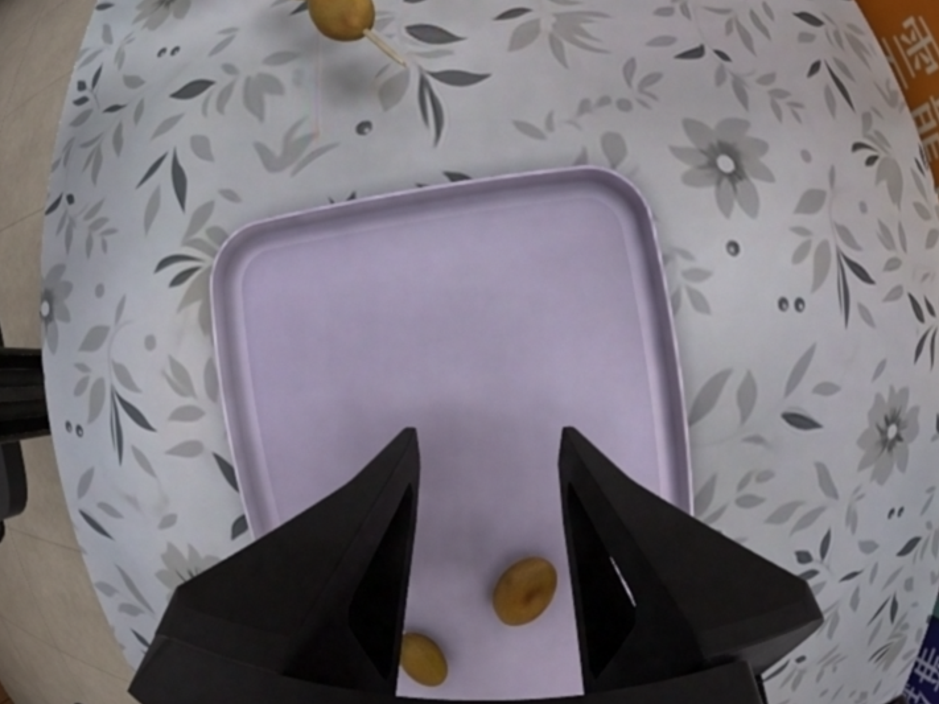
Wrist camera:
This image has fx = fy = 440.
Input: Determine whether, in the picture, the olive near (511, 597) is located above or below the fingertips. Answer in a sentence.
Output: In the picture, the olive near (511, 597) is below the fingertips.
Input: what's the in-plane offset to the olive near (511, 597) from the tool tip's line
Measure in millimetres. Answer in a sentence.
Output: Depth aside, aligning with the olive near (511, 597) needs a move of 12 mm to the right and 107 mm down.
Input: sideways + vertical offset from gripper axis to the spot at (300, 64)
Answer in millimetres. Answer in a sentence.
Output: The in-plane displacement from the gripper axis to the spot at (300, 64) amounts to 109 mm to the left and 115 mm up.
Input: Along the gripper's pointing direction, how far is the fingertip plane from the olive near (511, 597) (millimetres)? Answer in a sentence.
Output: The forward distance from the fingertips along the gripper's pointing direction to the olive near (511, 597) is 8 mm.
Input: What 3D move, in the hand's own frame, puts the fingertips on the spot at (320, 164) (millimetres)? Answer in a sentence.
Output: The gripper-frame move from the fingertips to the spot at (320, 164) is 87 mm to the left, 57 mm up and 135 mm forward.
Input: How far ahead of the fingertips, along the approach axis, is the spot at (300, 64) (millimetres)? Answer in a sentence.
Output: The spot at (300, 64) lies ahead of the gripper tips, along the gripper axis, by 168 mm.
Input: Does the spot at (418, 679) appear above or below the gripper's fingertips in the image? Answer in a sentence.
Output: In the image, the spot at (418, 679) is below the gripper's fingertips.
